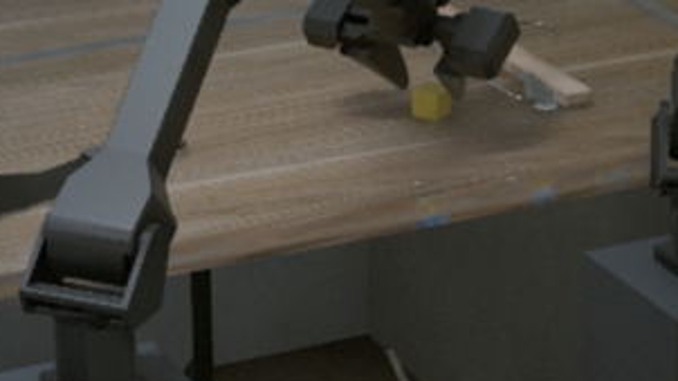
Operator: Which is more close to camera, the point at column 88, row 346 or the wooden bar at column 542, row 79?
Robot: The point at column 88, row 346
Operator: distance camera the point at column 75, row 166
Use feet.
Robot: 8 feet
Operator: Find the depth of the point at column 434, row 140. Use feet.
Robot: 8 feet
Operator: Is the distance from the camera to the point at column 286, row 209 smaller than the distance from the camera to the point at column 79, row 21? (yes/no)
Robot: Yes
